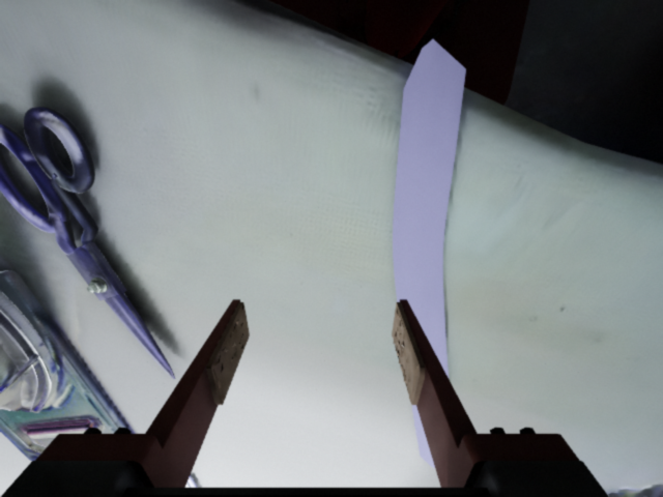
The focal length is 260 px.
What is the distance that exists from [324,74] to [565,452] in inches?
7.82

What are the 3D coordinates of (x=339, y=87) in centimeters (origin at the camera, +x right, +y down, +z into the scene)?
(0.5, -10.3, 16.6)

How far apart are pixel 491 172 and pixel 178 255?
24.9 centimetres

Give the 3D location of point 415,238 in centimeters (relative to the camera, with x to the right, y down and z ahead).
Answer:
(6.4, -0.7, 19.7)

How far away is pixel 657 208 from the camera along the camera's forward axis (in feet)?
0.60

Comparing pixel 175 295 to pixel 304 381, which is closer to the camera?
pixel 175 295

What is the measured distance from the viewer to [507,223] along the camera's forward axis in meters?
0.19

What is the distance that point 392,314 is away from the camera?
22.7 cm

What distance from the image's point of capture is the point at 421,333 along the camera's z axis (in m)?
0.11

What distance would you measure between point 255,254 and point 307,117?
111mm

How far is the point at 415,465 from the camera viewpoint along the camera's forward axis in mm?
303

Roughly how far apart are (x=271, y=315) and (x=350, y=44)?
0.21 m

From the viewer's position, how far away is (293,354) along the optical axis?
0.824 ft

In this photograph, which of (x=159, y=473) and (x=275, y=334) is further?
(x=275, y=334)

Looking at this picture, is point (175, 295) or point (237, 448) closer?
point (175, 295)

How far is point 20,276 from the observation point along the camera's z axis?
0.774 feet

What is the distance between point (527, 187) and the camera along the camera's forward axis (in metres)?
0.18
